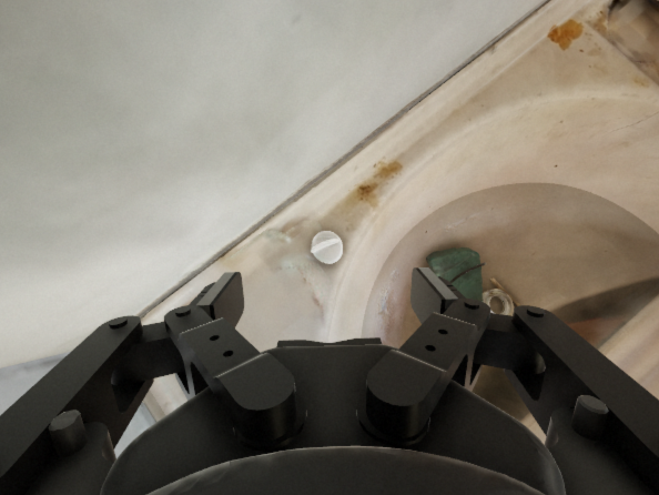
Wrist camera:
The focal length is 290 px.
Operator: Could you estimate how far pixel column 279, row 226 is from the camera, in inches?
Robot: 8.8 in or so.
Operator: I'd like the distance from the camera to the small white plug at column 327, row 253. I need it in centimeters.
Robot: Its depth is about 22.4 cm.
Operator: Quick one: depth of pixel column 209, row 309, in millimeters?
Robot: I'd say 110 mm.
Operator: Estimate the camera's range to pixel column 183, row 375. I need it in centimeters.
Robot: I'd say 10.0 cm.
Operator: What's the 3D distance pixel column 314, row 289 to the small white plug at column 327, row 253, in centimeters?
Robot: That's roughly 3.1 cm.
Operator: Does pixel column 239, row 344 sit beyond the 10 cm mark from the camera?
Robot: no
